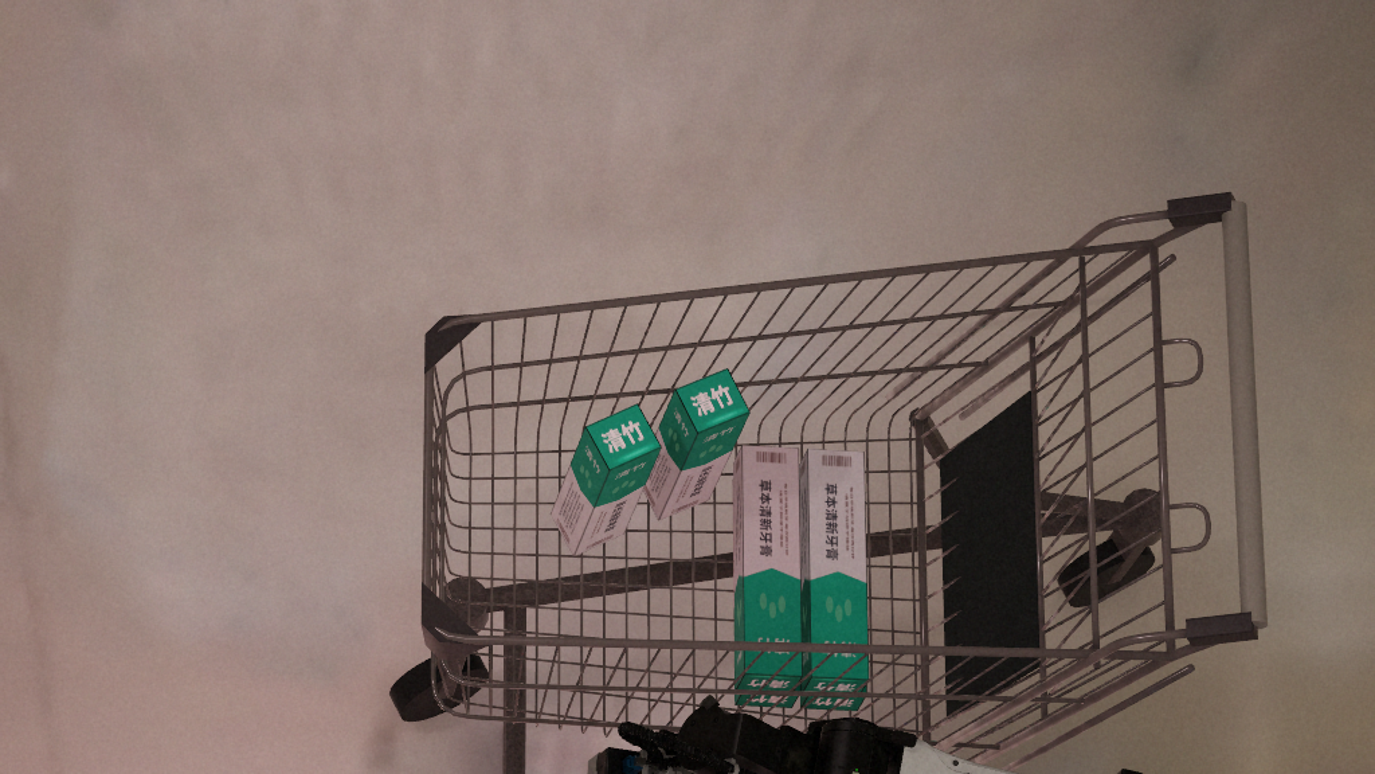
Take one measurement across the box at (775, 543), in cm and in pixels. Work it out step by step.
Physical size: about 6.2 cm
Edges: (734, 543), (800, 543)
Apparent size = 800 - 734 = 66 px
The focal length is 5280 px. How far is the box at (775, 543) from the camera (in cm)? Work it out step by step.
Depth = focal length * physical size / apparent size = 5280 * 6.2 / 66 = 496.0 cm
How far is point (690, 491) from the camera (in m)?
4.813
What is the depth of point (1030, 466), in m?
4.713
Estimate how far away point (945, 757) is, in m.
4.240
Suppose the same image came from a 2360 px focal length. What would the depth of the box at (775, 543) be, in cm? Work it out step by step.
Depth = focal length * physical size / apparent size = 2360 * 6.2 / 66 = 221.7 cm
